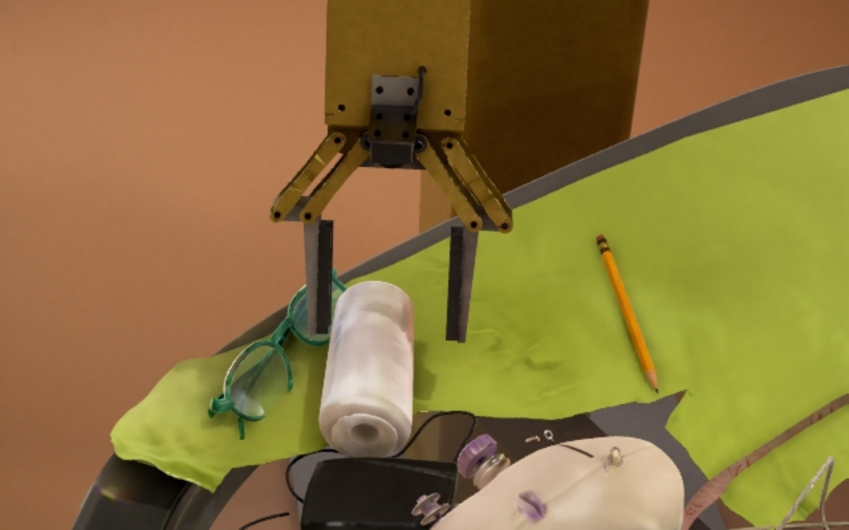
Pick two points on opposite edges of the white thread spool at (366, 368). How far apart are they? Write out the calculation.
Physical span: about 5.3 cm
Edge pixels: (326, 368), (412, 369)
Apparent span = sqrt((412 - 326)^2 + (369 - 368)^2) = 86 px
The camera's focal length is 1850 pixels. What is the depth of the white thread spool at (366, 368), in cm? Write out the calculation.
Depth = focal length * physical span / apparent span = 1850 * 5.3 / 86 = 114.0 cm
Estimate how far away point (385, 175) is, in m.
2.398
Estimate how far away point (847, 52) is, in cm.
260.8
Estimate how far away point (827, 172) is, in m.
1.332
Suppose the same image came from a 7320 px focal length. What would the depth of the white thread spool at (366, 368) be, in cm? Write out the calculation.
Depth = focal length * physical span / apparent span = 7320 * 5.3 / 86 = 451.1 cm
